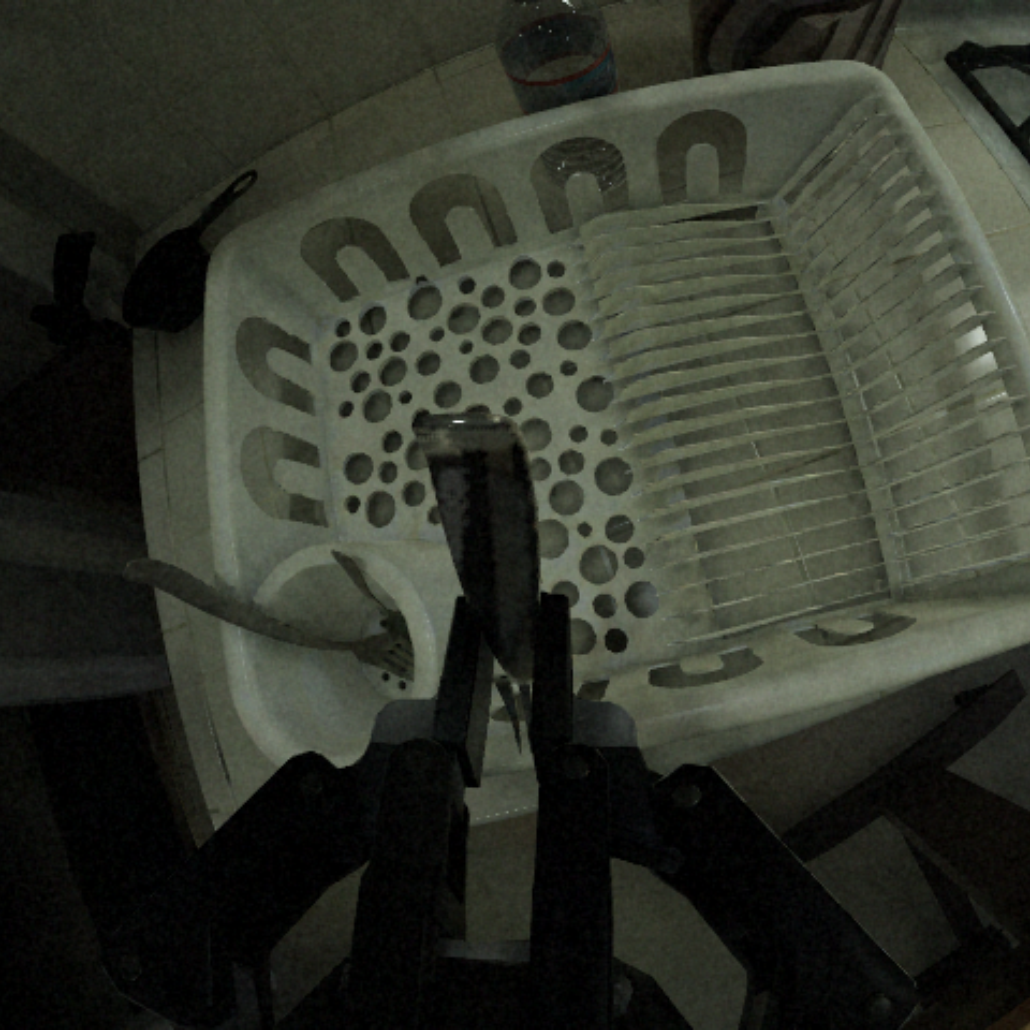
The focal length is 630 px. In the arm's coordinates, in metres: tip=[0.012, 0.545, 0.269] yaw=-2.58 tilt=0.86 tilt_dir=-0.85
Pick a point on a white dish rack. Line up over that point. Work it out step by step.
White dish rack: at (271, 696)
Going straight down, the gripper lands at: (616, 612)
Error right in the picture: about -0.173 m
Error up in the picture: about -0.050 m
Picture right, in the arm's axes = (cos(yaw), sin(yaw)) = (cos(-2.58), sin(-2.58)) = (-0.846, -0.533)
Picture up, in the arm's axes = (-sin(yaw), cos(yaw)) = (0.533, -0.846)
Move = error right * picture right + error up * picture up = -0.173 * (-0.846, -0.533) + (-0.050) * (0.533, -0.846) = (0.120, 0.135) m
Goal = tip + move = (0.012, 0.545) + (0.120, 0.135) = (0.132, 0.680) m
Distance to move = sqrt(0.120^2 + 0.135^2) = 0.181 m
Lined up before moving (within 0.02 m)? 0.181 >= 0.02, so no
